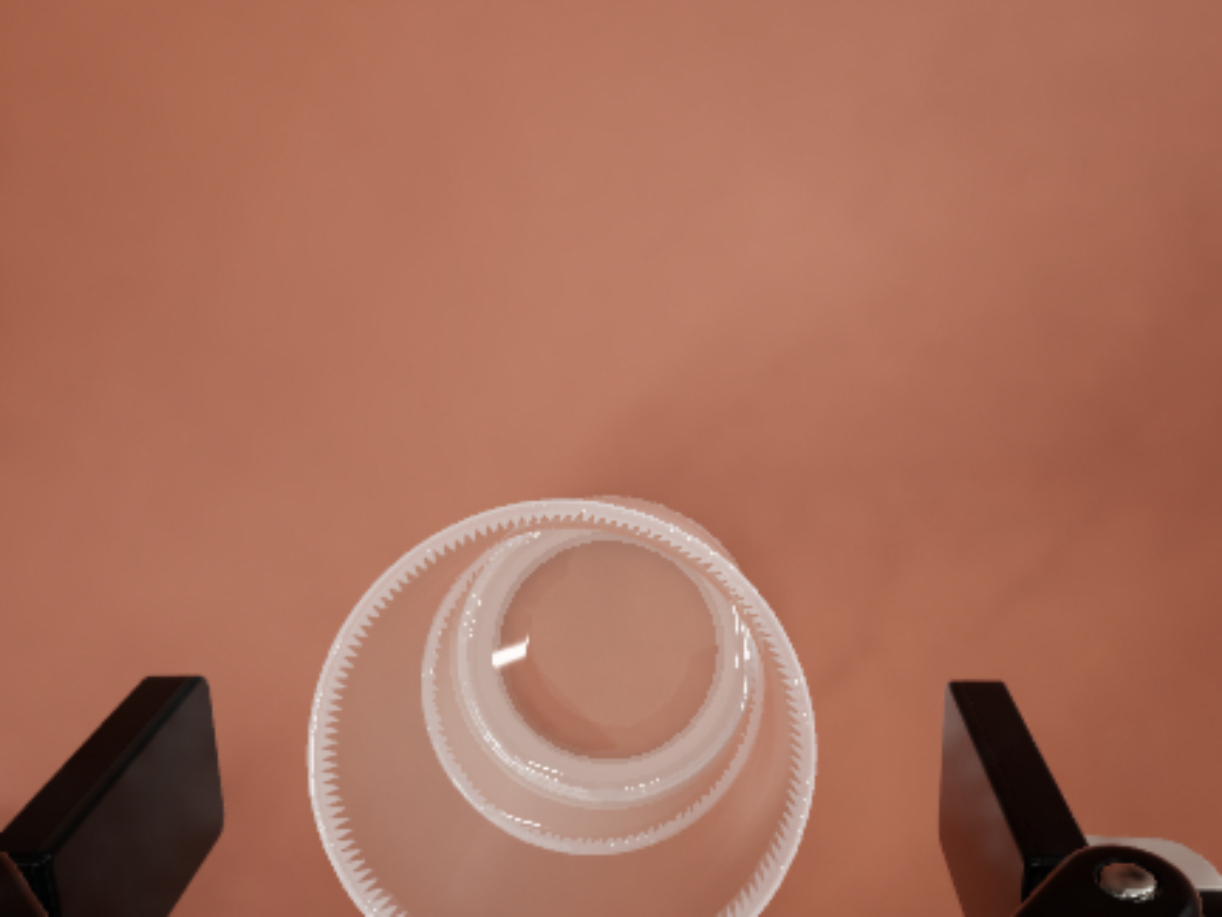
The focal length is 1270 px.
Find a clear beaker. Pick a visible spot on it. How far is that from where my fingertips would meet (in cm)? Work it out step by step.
Where the fingertips would meet: at (587, 698), depth: about 16.5 cm
Clear beaker: at (524, 660), depth: about 18.9 cm
Ahead = object depth - fingertip depth = 18.9 - 16.5 = 2.4 cm
Right of the fingertips: about -1.2 cm
Down from the fingertips: about -0.1 cm
Distance = sqrt(ahead^2 + right^2 + down^2) = sqrt(2.4^2 + (-1.2)^2 + (-0.1)^2) = 2.7 cm
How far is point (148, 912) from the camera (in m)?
0.134
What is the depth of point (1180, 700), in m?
0.219
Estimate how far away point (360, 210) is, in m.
0.217
